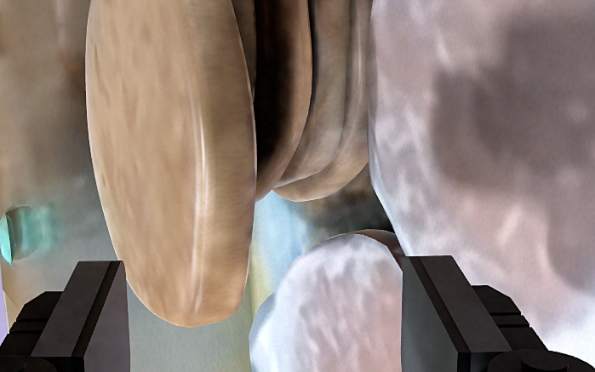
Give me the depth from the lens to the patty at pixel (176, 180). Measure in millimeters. It's 214mm away.
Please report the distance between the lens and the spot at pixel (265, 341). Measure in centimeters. It's about 30.6cm away.
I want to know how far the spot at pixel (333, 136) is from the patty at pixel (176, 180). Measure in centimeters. roughly 4.6cm
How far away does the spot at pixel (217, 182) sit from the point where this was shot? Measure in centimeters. Roughly 20.3cm from the viewpoint.
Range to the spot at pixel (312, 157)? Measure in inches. 9.6in.
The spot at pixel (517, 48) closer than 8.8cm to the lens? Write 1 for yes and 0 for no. 0
